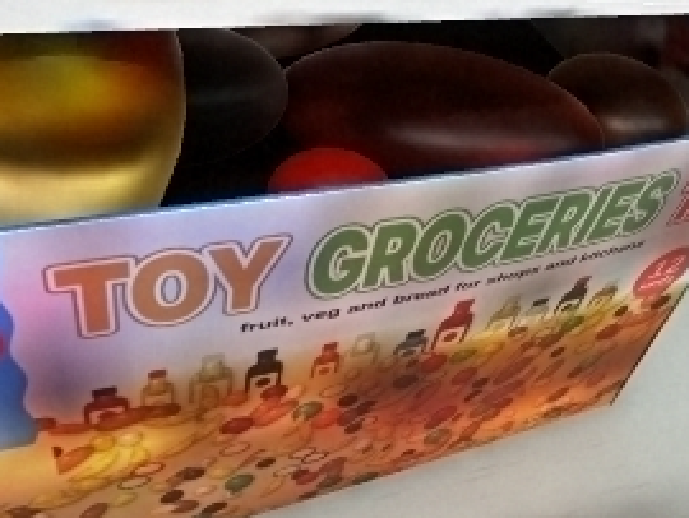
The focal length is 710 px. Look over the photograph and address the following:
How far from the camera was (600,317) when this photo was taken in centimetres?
25.1

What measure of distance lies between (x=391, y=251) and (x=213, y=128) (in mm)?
57

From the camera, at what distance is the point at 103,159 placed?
0.439ft

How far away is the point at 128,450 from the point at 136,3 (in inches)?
5.26

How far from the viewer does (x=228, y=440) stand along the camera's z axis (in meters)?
0.222

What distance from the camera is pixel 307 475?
0.850 ft

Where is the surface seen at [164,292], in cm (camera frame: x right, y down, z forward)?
(-3.9, 0.6, 16.1)

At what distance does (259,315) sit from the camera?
17.8 cm

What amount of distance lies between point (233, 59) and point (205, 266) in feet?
0.202

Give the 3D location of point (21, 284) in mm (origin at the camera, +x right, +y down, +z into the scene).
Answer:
(-63, 4, 146)

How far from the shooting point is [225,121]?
7.29 inches

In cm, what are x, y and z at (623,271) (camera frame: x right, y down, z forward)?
(9.0, 0.3, 23.0)

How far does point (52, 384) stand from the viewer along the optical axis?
0.574ft

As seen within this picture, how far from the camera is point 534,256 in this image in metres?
0.200

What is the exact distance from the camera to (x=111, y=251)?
14.6 centimetres
